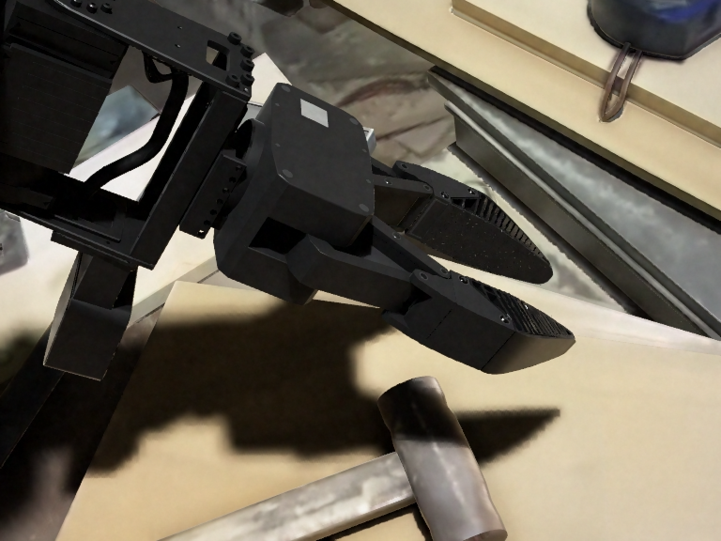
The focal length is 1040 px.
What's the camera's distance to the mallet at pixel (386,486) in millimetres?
approx. 507 mm

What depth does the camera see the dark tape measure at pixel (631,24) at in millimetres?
approx. 651 mm

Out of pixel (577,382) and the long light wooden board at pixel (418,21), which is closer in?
pixel (577,382)

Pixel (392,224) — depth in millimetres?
approx. 497 mm

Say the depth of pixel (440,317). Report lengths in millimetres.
approx. 435 mm

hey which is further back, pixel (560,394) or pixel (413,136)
pixel (413,136)

